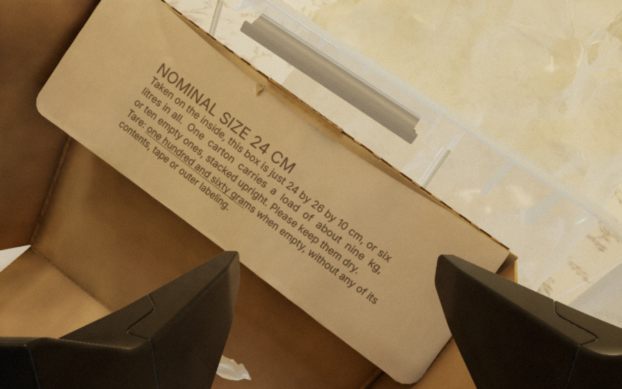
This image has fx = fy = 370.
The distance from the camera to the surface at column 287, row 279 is 20.6cm.
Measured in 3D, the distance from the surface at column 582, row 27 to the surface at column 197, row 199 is 124.6cm.
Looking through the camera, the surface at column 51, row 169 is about 27.1cm away.
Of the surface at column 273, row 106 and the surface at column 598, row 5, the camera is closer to the surface at column 273, row 106.
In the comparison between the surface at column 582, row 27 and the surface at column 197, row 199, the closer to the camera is the surface at column 197, row 199.
